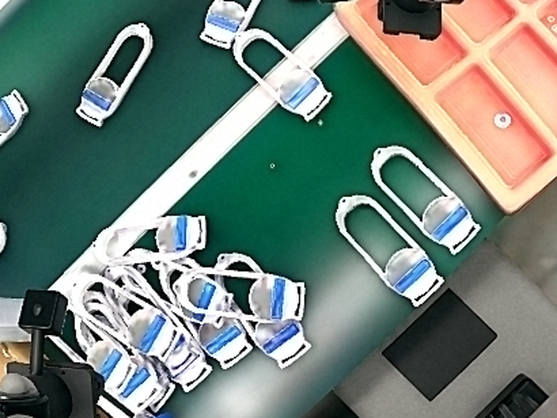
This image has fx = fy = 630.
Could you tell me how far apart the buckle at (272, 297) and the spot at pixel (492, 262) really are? 71.3 cm
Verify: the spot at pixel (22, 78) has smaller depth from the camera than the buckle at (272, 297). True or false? False
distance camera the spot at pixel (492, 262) 126.9 cm
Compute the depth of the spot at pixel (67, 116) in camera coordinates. 84.1 cm
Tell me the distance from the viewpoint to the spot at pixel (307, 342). 72.0 cm
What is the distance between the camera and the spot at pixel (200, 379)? 73.9 cm
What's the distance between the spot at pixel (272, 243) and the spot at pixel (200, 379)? 18.8 cm
